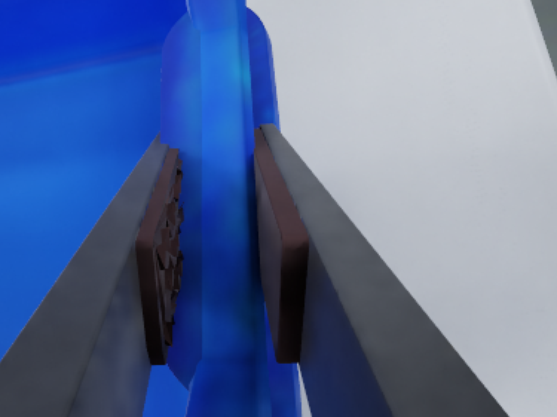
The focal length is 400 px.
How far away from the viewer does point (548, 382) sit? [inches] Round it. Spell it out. eight inches
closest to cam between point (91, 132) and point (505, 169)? point (91, 132)
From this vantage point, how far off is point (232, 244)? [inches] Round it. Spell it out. three inches
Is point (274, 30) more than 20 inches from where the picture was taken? no
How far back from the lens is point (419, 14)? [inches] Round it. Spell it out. ten inches
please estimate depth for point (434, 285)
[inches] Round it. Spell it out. eight inches
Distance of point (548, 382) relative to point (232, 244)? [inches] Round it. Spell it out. seven inches
